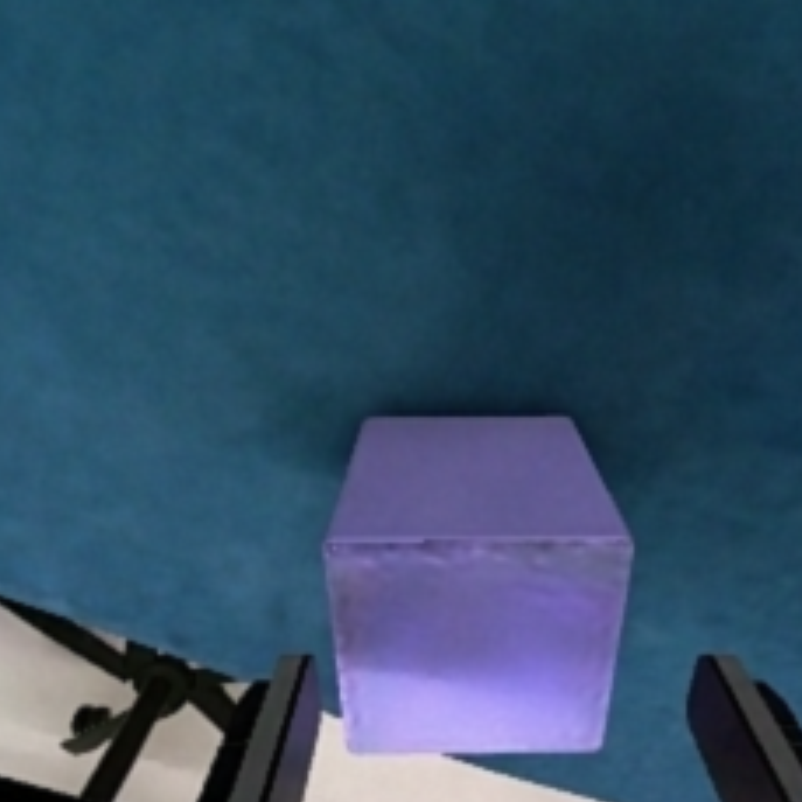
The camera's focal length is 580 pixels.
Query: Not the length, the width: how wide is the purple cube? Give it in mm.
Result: 68
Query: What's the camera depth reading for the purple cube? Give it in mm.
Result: 133
